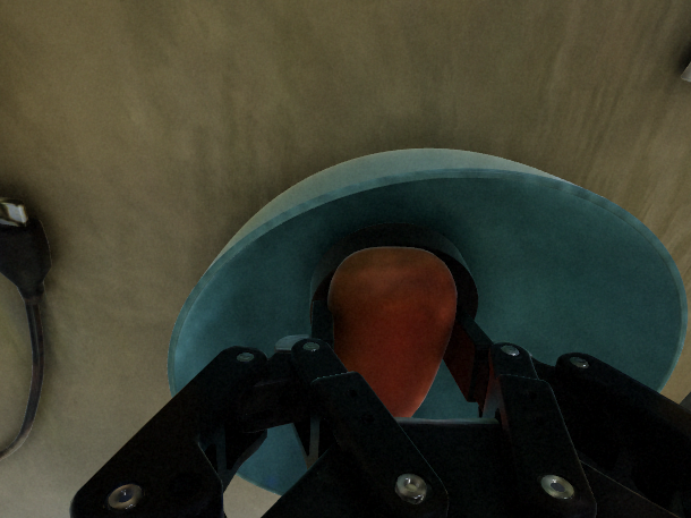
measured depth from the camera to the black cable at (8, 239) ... 15.9cm
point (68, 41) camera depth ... 13.3cm
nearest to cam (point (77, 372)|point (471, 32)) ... Point (471, 32)
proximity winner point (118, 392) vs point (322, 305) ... Point (322, 305)
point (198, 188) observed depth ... 16.6cm
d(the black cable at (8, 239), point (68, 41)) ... 8.1cm
